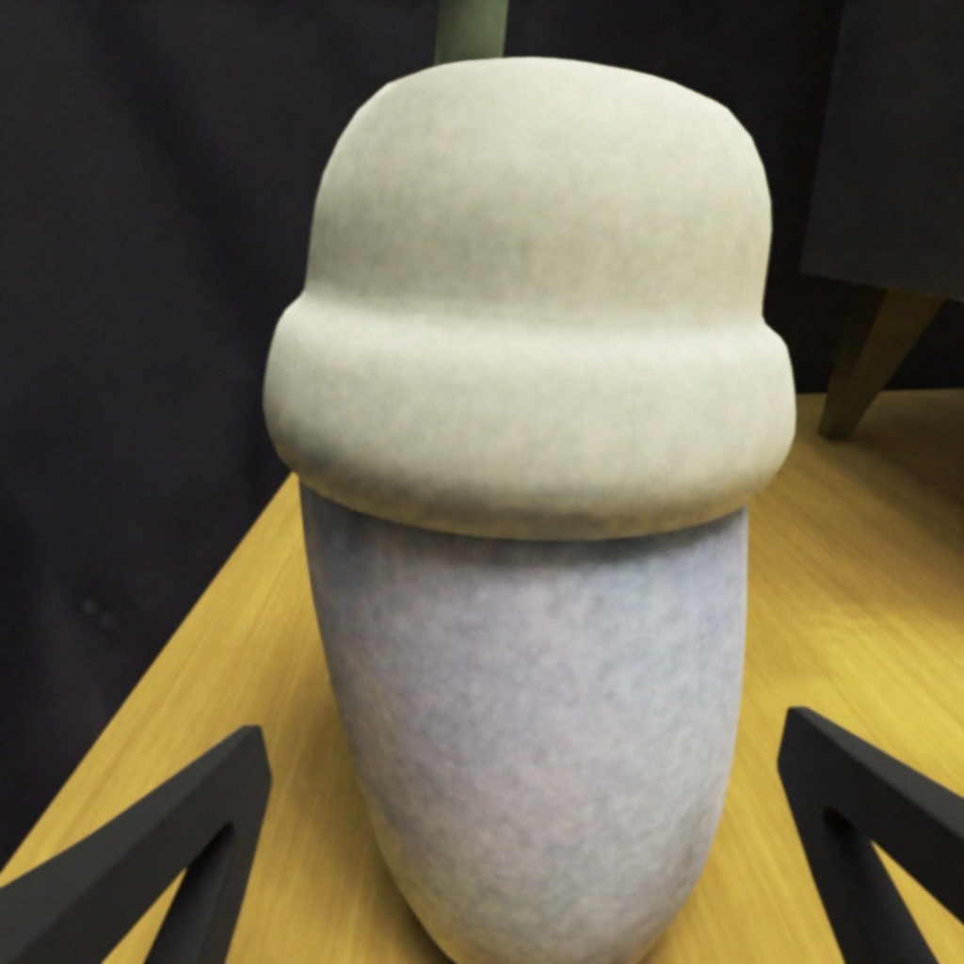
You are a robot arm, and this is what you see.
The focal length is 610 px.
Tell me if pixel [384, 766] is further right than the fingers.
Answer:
no
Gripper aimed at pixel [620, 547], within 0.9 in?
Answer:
no
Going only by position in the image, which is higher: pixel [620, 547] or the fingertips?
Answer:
pixel [620, 547]
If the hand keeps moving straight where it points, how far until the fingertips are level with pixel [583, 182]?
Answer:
18 mm
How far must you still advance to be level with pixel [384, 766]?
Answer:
6 mm
